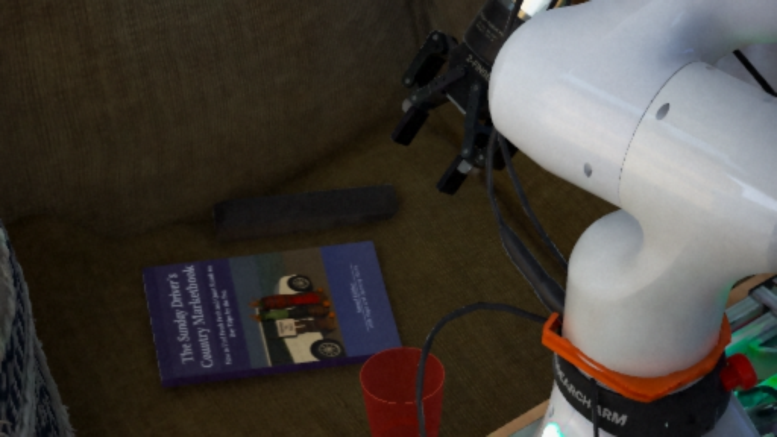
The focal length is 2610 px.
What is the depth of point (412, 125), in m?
2.364
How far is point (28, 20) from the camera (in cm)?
243.0
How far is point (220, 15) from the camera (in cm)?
249.7
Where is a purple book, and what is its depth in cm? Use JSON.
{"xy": [246, 295], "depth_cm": 249.8}
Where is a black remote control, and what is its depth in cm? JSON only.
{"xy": [316, 210], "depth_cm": 258.3}
